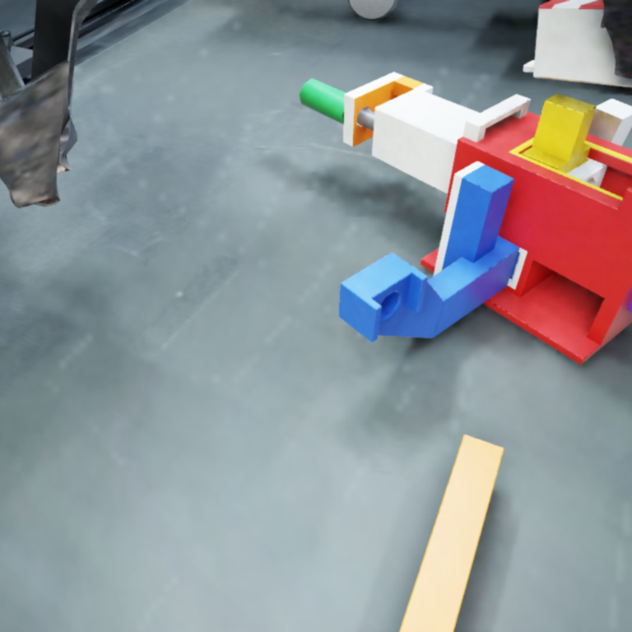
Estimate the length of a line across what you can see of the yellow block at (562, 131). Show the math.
Real size ≈ 1.8 cm
Endpoints: (539, 122), (584, 141)
Size in the image = √((584 - 539)² + (141 - 122)²) = 49 px
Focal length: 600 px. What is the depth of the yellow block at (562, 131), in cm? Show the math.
Depth = focal length × real size / size in the image = 600 × 1.8 / 49 = 22.0 cm
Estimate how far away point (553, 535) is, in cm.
18.9
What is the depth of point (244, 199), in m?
0.335
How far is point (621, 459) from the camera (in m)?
0.205
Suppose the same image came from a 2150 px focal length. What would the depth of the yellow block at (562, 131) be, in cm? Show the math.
Depth = focal length × real size / size in the image = 2150 × 1.8 / 49 = 79.0 cm
